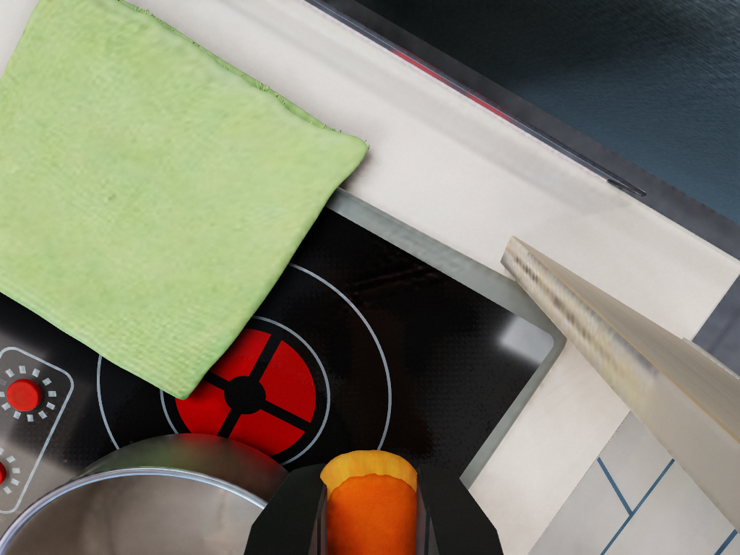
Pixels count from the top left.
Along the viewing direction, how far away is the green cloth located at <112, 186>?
0.211 m
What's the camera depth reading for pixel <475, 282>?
0.226 m
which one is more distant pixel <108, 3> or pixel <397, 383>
pixel <397, 383>
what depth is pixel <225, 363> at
0.236 m
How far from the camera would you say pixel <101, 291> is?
0.220 m
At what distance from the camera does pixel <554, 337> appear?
0.230 m
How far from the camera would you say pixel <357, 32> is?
0.210 m
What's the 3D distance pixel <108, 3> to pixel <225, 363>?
0.124 m
